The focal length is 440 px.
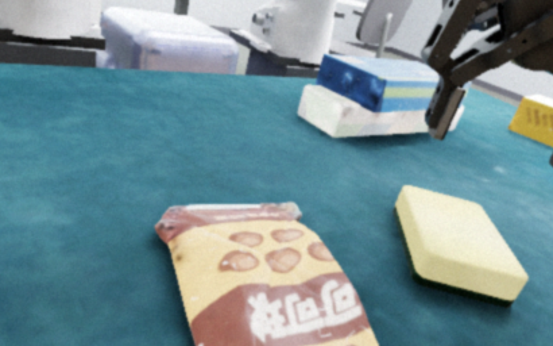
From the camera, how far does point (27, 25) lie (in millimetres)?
584

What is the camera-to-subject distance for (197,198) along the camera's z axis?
13.38 inches

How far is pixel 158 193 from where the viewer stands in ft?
1.087

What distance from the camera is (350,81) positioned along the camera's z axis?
21.79 inches

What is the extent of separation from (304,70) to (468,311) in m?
0.667

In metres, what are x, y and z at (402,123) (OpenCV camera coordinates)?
(0.176, -0.068, 0.617)

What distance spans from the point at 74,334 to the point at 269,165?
254 mm

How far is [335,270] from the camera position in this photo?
0.258 metres

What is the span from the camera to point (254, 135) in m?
0.487

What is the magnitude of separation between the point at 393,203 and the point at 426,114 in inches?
4.93

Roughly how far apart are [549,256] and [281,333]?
30.6cm

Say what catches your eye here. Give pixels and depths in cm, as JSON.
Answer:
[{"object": "yellow sponge", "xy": [455, 241], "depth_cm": 32.0}, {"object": "blue box", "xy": [408, 93], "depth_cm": 56.2}]

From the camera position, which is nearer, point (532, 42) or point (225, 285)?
point (225, 285)

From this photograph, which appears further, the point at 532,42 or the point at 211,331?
the point at 532,42

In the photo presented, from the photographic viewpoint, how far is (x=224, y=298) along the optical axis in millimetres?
219

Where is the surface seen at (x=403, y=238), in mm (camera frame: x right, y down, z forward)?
(102, 52, 350)

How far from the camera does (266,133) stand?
0.503 m

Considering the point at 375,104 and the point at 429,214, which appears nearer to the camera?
the point at 429,214
